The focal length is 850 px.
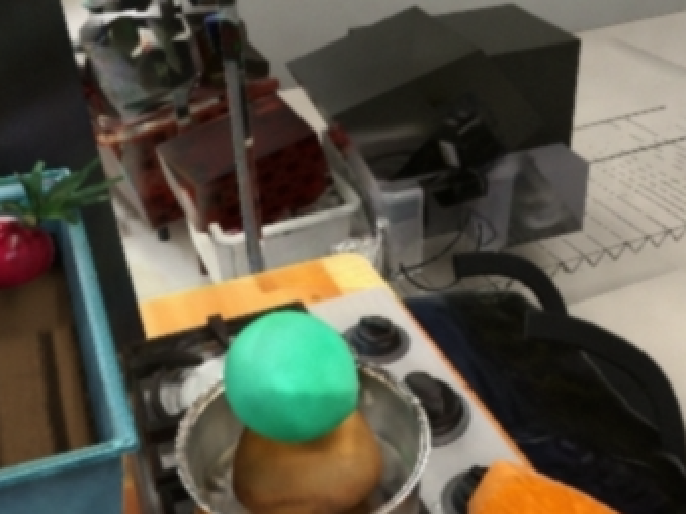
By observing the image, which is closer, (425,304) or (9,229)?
(9,229)

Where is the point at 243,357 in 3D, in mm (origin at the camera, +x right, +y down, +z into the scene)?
(-45, 45, 393)

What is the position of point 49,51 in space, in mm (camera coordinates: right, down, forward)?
(-182, -127, 522)

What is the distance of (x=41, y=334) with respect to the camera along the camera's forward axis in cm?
45.6

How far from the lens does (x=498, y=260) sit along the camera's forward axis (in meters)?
1.399

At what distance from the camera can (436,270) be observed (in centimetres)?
175.0

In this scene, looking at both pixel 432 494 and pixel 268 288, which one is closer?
pixel 432 494

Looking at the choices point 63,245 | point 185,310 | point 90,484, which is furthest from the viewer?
point 185,310

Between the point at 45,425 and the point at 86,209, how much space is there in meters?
0.219

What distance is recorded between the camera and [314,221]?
1410 mm

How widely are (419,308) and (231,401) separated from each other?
875 mm

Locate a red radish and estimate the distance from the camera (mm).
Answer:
(29, 245), 491 mm

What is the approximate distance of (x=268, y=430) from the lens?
396 mm

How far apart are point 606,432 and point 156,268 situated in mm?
995

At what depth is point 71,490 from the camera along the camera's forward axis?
0.345 meters

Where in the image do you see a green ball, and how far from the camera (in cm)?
[274, 395], 38.4 cm

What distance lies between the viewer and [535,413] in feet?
3.964

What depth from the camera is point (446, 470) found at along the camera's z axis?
0.520 m

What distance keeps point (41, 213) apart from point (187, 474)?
179 mm

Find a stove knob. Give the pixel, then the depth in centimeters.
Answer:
(381, 338), 60.6 centimeters
